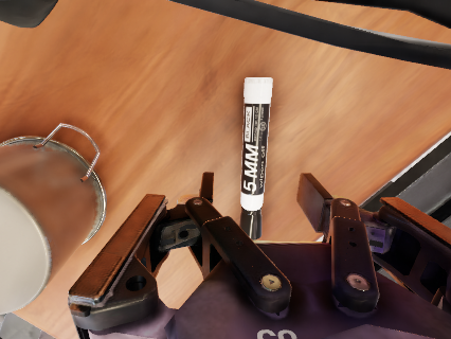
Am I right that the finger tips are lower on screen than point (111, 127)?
Yes.
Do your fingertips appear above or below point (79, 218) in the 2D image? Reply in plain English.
In the 2D image, the fingertips are above point (79, 218).
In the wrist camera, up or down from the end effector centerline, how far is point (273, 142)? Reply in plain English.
Estimate: 2.2 centimetres up.
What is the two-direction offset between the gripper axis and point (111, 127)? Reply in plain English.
Move the gripper 10.2 centimetres left and 3.3 centimetres up.
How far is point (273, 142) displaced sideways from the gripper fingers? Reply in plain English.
It's 1.6 centimetres right.
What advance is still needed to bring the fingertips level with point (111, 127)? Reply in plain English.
It's 2.3 centimetres.
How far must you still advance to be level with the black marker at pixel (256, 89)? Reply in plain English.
0.8 centimetres along the approach axis.
